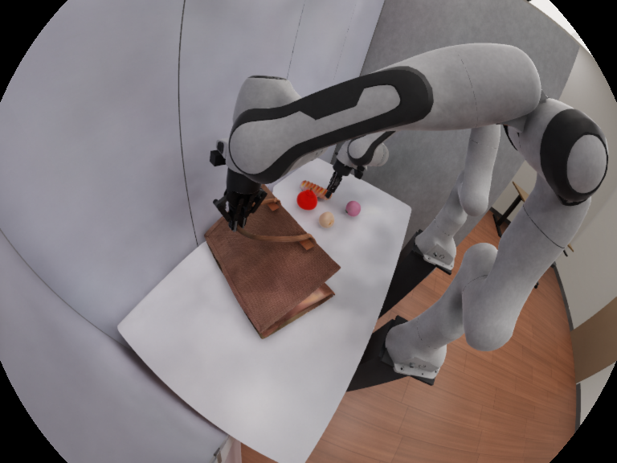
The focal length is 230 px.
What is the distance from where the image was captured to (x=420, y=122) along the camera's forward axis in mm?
202

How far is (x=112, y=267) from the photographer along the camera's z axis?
380 millimetres

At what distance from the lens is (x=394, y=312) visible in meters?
1.530

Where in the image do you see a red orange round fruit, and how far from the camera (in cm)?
(310, 202), 88.5 cm

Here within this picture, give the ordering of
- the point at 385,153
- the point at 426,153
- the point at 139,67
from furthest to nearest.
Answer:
the point at 426,153 → the point at 385,153 → the point at 139,67

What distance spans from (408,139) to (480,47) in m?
1.255

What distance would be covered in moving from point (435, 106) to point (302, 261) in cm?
45.5

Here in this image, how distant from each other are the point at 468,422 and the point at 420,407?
509 millimetres

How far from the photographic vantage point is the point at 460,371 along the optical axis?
1.250 m

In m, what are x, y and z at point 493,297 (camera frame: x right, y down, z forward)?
(0.313, 0.112, 0.290)

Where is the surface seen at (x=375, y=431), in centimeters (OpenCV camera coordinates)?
(38.5, 114.7, 93.2)

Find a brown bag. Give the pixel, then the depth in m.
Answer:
(292,282), 0.552 m

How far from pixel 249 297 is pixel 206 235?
0.263 m

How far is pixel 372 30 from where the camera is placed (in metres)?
0.901

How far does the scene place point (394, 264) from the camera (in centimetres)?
83.2

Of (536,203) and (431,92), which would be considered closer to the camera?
(431,92)

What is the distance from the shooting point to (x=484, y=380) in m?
1.199

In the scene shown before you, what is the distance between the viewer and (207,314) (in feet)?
1.811

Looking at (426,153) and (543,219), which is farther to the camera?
(426,153)
